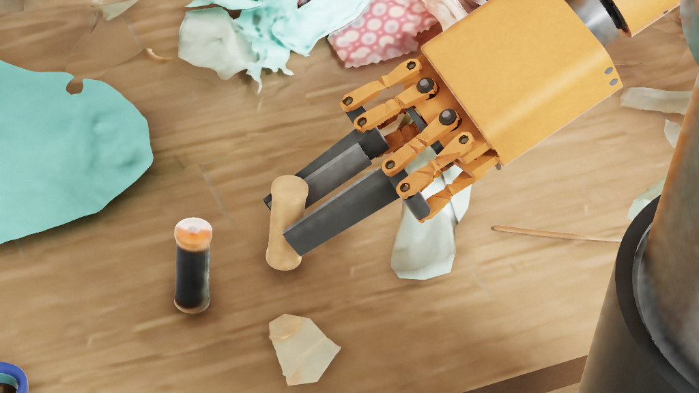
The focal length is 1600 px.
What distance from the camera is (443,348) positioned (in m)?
0.91

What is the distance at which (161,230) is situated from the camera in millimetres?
961

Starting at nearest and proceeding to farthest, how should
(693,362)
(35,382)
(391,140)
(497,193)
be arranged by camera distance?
(693,362) < (35,382) < (391,140) < (497,193)

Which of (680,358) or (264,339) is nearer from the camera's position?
(680,358)

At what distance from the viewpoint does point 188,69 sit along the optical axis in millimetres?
1069

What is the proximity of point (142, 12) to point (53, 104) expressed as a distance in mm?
136

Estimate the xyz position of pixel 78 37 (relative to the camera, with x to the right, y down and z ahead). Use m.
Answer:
(-0.184, -0.108, 1.084)

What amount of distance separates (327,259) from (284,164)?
0.09 m

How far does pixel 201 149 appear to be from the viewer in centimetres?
101.4

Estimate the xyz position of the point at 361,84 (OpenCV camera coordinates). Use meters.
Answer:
(0.008, -0.075, 1.073)

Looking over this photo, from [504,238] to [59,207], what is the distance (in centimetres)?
27.0

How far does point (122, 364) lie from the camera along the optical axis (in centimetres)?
88.6

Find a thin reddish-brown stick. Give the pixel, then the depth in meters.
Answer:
[540, 233], 0.981 meters

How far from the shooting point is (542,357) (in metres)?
0.91

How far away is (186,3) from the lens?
1120mm

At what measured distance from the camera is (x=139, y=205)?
0.97 metres

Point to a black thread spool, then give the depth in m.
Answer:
(192,239), 0.876 m

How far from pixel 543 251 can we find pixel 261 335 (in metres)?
0.19

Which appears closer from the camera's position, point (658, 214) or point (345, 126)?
point (658, 214)

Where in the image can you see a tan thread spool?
(284,254)
